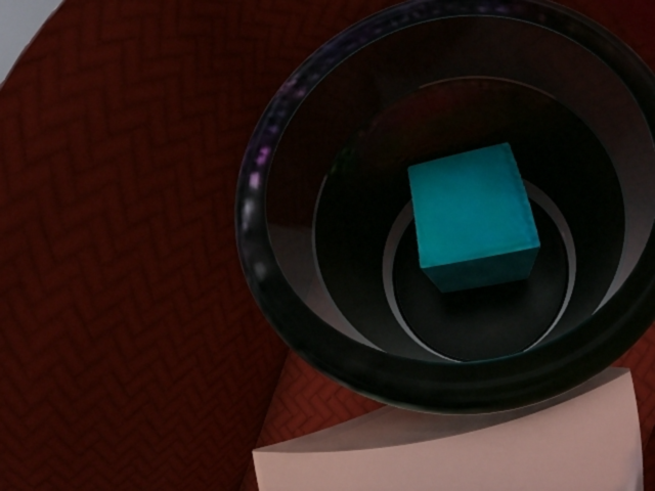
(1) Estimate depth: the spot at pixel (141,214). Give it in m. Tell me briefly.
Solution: Around 0.084 metres.
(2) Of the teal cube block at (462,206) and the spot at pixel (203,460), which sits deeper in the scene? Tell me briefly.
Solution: the spot at pixel (203,460)
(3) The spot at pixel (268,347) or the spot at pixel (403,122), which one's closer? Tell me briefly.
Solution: The spot at pixel (403,122) is nearer the lens.
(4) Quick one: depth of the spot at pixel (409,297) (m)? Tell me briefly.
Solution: About 0.136 metres from the camera.
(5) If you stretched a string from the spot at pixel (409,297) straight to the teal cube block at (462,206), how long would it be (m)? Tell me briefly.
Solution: My estimate is 0.057 metres.
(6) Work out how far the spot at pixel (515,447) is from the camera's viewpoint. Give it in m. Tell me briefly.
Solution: Depth: 0.029 metres.
